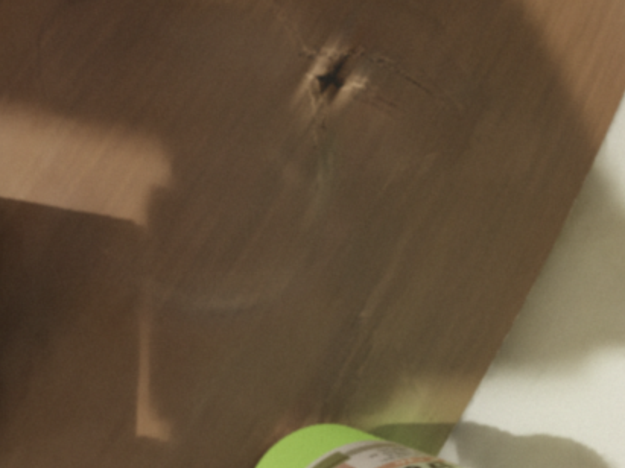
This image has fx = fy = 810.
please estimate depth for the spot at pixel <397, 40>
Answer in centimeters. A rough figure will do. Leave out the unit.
32

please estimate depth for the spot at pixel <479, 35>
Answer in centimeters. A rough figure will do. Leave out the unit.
34

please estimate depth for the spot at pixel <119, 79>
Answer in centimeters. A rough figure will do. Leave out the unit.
28

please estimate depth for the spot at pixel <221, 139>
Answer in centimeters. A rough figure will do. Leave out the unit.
30

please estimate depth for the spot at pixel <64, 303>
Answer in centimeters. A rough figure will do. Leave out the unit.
28

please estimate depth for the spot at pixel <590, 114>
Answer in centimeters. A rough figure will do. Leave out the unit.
36

